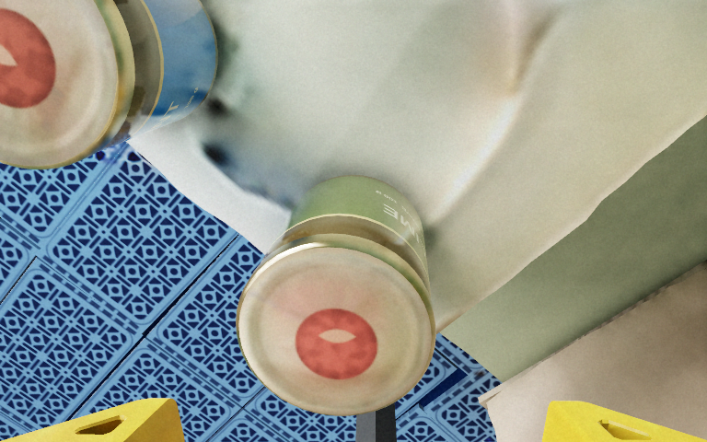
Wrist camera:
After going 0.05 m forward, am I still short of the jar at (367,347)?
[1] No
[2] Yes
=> [1] No
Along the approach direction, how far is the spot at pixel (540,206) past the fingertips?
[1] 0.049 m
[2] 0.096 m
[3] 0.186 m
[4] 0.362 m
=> [2] 0.096 m
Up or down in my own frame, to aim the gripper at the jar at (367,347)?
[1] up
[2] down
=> [2] down
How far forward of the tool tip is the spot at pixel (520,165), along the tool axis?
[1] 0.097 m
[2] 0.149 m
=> [1] 0.097 m
